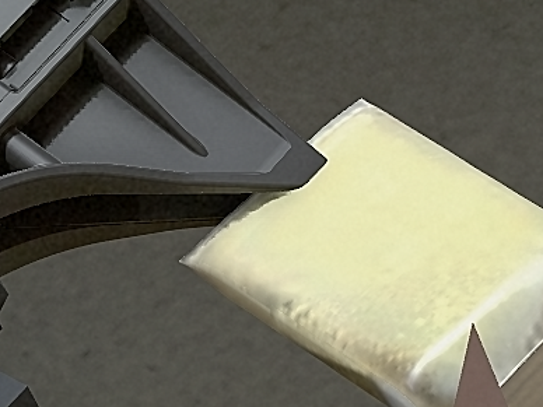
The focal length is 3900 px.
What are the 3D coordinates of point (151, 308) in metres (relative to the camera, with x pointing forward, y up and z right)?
(2.648, -0.071, -0.081)

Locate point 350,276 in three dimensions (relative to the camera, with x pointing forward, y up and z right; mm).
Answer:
(1116, -21, 23)

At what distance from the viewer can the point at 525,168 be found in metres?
2.630

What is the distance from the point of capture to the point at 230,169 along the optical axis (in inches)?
44.95

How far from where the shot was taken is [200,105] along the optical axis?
1.149 metres

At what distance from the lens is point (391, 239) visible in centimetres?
112.2

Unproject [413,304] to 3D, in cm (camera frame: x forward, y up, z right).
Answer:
(110.4, -2.9, 4.0)

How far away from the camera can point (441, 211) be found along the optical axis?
1125 millimetres

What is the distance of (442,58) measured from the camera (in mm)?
2729

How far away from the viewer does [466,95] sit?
2.695 meters

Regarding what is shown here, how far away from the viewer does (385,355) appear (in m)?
1.095

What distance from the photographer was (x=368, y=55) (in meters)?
2.754
